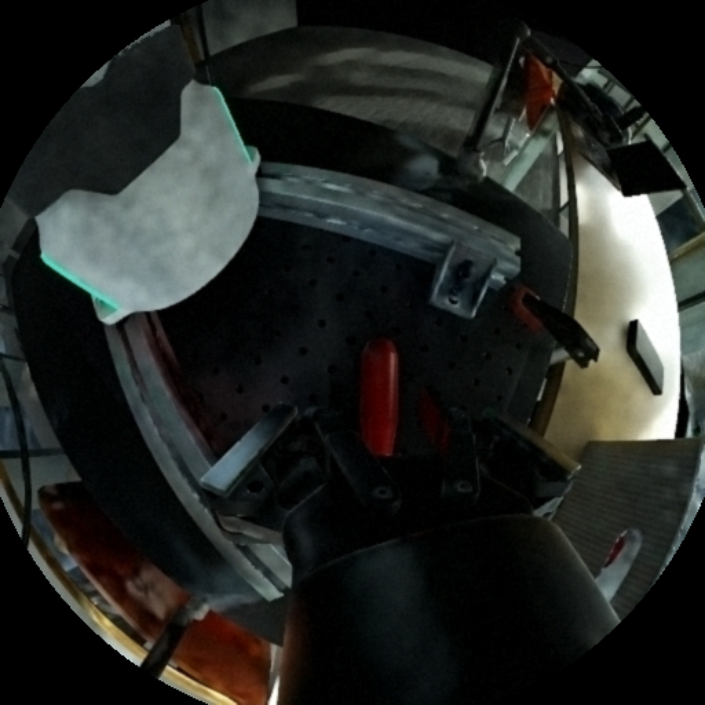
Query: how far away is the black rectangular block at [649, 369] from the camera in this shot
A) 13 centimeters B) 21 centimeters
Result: B)
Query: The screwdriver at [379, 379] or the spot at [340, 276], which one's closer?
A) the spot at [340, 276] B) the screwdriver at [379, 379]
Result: B)
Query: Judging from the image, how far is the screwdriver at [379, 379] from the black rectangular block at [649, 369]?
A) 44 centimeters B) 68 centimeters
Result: A)
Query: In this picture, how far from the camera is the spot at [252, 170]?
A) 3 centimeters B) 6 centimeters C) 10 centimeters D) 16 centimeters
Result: D)
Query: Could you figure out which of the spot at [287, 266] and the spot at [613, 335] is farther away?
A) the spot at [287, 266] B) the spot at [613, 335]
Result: B)
